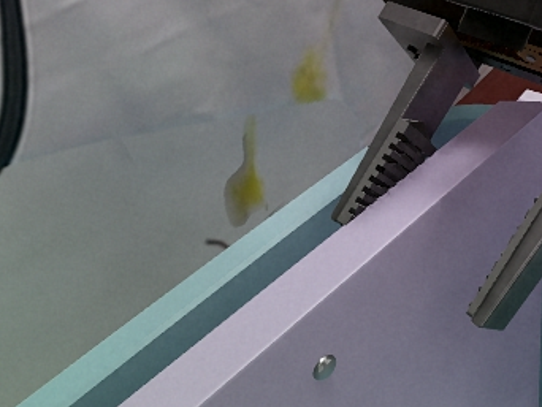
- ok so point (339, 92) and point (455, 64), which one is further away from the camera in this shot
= point (339, 92)
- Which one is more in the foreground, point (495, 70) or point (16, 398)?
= point (16, 398)
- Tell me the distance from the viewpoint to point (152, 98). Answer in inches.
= 12.2
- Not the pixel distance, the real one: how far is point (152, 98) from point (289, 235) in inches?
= 6.4
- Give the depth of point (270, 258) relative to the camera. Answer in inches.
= 7.4
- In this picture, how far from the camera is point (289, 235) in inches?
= 7.4
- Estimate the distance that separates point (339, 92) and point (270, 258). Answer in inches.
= 11.1
